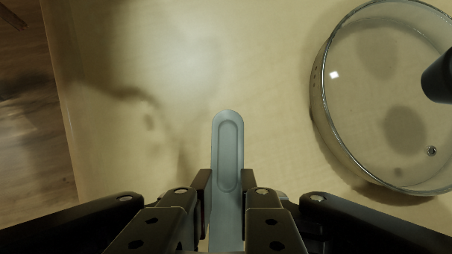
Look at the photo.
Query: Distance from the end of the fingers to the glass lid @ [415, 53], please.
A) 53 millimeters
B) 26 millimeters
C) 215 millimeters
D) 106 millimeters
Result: C)
